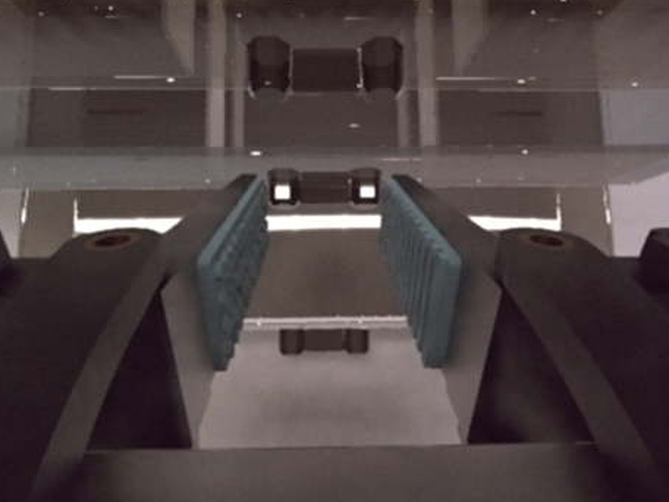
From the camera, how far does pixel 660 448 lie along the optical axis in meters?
0.019

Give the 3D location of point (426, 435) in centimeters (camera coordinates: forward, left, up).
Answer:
(15.5, -3.9, -7.9)

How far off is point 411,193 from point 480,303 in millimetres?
46

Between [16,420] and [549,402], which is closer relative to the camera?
[16,420]

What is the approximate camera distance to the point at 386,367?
0.519 ft

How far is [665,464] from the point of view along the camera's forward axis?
0.018m

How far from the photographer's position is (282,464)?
0.023 meters

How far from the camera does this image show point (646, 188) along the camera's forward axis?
0.574ft

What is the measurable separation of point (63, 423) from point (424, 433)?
0.527ft

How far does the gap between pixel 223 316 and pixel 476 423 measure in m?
0.043

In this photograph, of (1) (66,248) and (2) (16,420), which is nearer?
(2) (16,420)

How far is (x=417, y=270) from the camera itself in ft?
0.238

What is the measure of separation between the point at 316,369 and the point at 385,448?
0.455 ft

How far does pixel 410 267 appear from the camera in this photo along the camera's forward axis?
77 millimetres

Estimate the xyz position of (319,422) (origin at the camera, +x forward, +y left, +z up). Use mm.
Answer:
(154, 7, -73)

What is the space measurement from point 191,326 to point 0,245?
0.025 metres

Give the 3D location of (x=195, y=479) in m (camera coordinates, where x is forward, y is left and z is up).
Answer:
(0.022, 0.009, -0.014)

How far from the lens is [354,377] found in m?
0.157

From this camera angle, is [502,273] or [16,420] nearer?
[16,420]

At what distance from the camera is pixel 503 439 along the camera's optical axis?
2.09 inches
